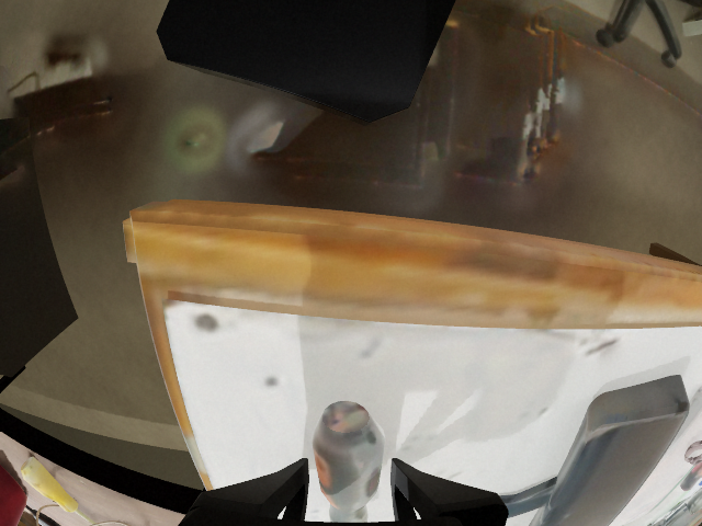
Query: Tell me whether the yellow screwdriver at column 45, row 484 is left or right of the end effector. Reply in plain English.
Result: To center on the yellow screwdriver at column 45, row 484, the arm must translate left.
Query: Does the TCP fall short of the yellow screwdriver at column 45, row 484 after 58 mm along its heading?
Result: no
Query: Along the gripper's forward direction, how far do the fingertips have left to the spot at column 528, row 498? Reply in plain English.
Result: The spot at column 528, row 498 lies ahead of the gripper tips, along the gripper axis, by 14 mm.
Query: Exercise: find the lateral displacement from the fingertips to the spot at column 554, row 480. Reply in plain English.
Result: The left/right displacement of the spot at column 554, row 480 relative to the tool tip is 126 mm to the right.
Query: So is the spot at column 528, row 498 left of the fingers, or right of them? Reply in plain English.
Result: To bring the tool in line with the spot at column 528, row 498, nudge it right.
